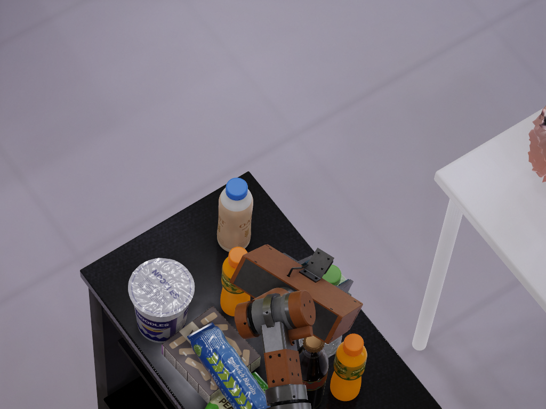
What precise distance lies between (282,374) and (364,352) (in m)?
0.403

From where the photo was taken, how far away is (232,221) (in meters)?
2.792

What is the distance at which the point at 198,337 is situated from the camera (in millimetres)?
2739

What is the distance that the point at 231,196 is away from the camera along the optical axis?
2748 mm

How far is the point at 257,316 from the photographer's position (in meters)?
2.299

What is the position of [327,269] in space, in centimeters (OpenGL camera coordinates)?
(7.3, -8.7, -250.6)

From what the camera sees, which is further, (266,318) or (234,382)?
(234,382)

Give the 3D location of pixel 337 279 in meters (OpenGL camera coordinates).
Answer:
(0.090, -0.105, -2.604)

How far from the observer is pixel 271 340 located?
2290 millimetres

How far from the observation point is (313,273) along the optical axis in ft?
8.223

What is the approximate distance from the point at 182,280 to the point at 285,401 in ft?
1.614

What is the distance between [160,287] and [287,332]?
1.520 ft

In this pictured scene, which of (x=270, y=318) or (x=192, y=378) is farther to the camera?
(x=192, y=378)

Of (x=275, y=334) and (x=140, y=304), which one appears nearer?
(x=275, y=334)

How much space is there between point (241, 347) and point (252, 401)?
4.37 inches

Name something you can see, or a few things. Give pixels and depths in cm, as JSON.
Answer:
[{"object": "orange juice bottle", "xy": [342, 375], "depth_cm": 268.7}, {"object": "blue snack packet", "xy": [241, 384], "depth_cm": 269.4}, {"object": "beige milk bottle", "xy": [238, 218], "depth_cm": 278.3}]

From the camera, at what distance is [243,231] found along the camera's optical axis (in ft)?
9.279

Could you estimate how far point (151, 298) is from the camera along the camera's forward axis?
8.888 feet
